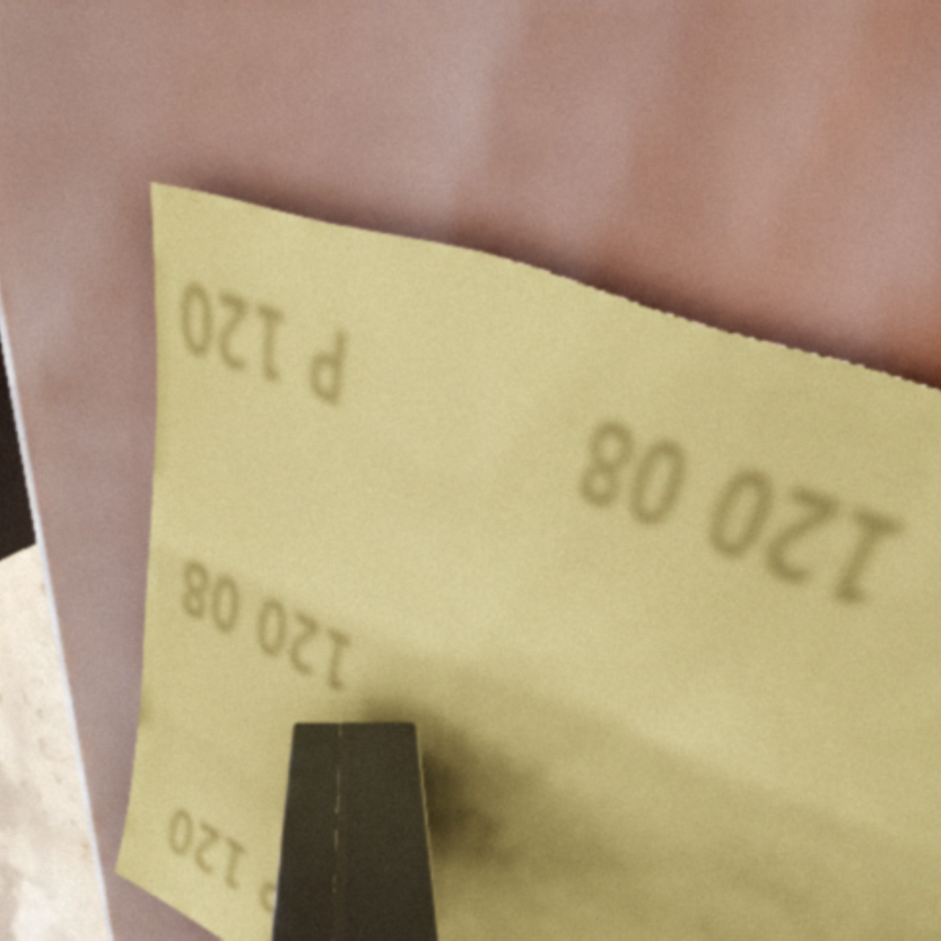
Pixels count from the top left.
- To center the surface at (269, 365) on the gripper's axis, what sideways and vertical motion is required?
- Move 0.9 cm to the left and 4.7 cm up.
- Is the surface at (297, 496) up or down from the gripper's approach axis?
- Shift up.
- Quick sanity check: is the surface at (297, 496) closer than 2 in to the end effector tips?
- Yep
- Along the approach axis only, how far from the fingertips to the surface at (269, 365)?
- Roughly 0.9 cm ahead of the tips.
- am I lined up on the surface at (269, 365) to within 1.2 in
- Nope
